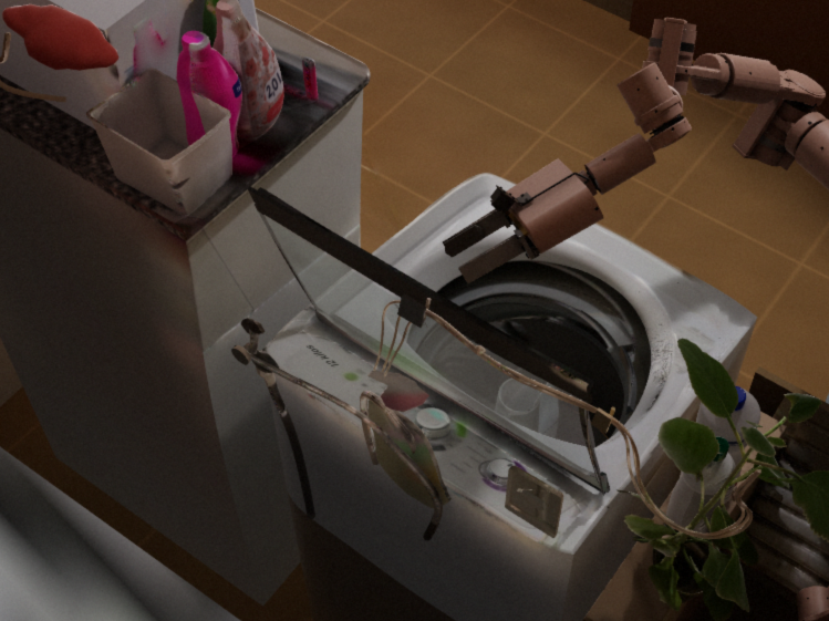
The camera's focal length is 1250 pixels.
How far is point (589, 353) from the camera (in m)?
2.552
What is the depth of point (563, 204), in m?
1.600
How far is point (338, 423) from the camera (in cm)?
201.4
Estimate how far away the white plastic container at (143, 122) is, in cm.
179.2
